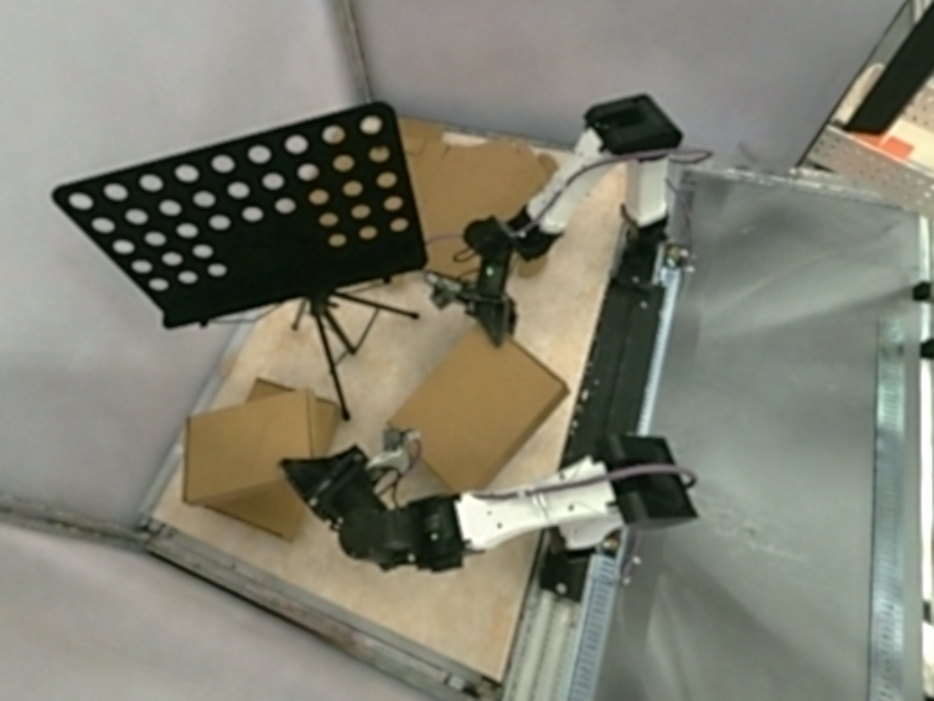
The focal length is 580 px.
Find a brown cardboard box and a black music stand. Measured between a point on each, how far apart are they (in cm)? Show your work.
Brown cardboard box: at (484, 435), depth ≈ 95.5 cm
Black music stand: at (264, 256), depth ≈ 78.0 cm
Offset across the image ≈ 43.3 cm
Depth offset = 95.5 − 78.0 = 17.5 cm
Total distance = √(offset across the image² + depth offset²) = √(43.3² + 17.5²) = 46.7 cm
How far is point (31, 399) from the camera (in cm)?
84.6
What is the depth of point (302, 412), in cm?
84.6
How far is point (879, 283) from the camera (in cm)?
112.5
